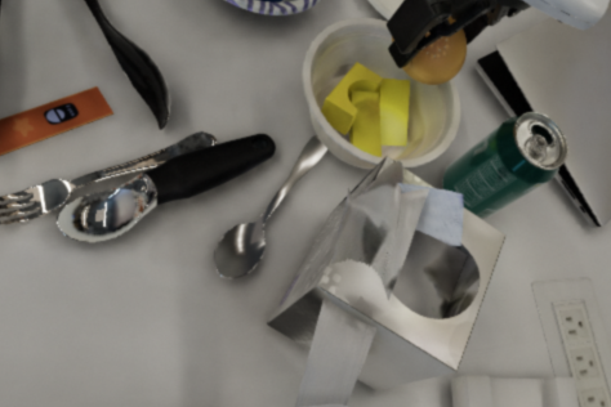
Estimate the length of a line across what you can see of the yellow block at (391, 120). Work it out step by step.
True size ≈ 6.4 cm
Endpoints: (390, 145), (394, 78)
Size in the image = √((394 - 390)² + (145 - 78)²) = 67 px
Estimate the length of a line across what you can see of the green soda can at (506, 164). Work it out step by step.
True size ≈ 6.3 cm
Endpoints: (484, 136), (529, 193)
Size in the image = √((529 - 484)² + (193 - 136)²) = 73 px
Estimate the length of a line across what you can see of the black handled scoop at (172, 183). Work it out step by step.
True size ≈ 18.1 cm
Endpoints: (62, 233), (273, 139)
Size in the image = √((273 - 62)² + (233 - 139)²) = 231 px
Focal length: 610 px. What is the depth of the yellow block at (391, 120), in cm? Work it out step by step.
Depth = focal length · true size / size in the image = 610 · 6.4 / 67 = 58.3 cm
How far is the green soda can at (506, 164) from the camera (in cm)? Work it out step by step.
Depth = focal length · true size / size in the image = 610 · 6.3 / 73 = 52.6 cm
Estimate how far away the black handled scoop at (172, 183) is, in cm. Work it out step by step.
Depth = focal length · true size / size in the image = 610 · 18.1 / 231 = 47.8 cm
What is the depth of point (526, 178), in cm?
50.9
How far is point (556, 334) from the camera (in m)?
0.59
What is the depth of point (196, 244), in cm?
48.9
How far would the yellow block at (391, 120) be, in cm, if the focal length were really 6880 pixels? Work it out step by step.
Depth = focal length · true size / size in the image = 6880 · 6.4 / 67 = 657.2 cm
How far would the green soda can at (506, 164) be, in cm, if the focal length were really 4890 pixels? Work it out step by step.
Depth = focal length · true size / size in the image = 4890 · 6.3 / 73 = 422.0 cm
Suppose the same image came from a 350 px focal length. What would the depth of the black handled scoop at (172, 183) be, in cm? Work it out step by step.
Depth = focal length · true size / size in the image = 350 · 18.1 / 231 = 27.4 cm
